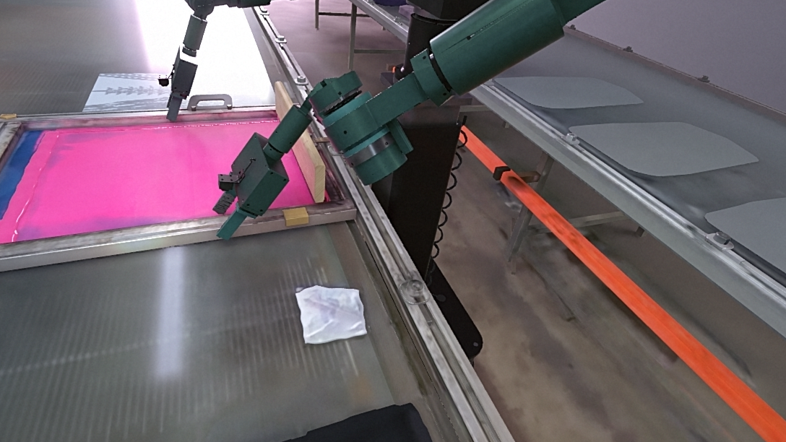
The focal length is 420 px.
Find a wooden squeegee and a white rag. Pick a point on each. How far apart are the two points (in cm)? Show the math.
Wooden squeegee: pixel (305, 152), depth ≈ 92.3 cm
White rag: pixel (333, 312), depth ≈ 70.5 cm
Offset across the image ≈ 30.8 cm
Depth offset = 92.3 − 70.5 = 21.8 cm
Straight-line distance = √(offset across the image² + depth offset²) = √(30.8² + 21.8²) = 37.7 cm
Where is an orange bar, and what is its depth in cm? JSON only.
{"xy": [758, 413], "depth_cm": 94.1}
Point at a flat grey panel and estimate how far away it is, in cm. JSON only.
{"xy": [556, 94], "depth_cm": 176.7}
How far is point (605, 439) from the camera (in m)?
1.38
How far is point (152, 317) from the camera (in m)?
0.66
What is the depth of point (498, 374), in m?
1.54
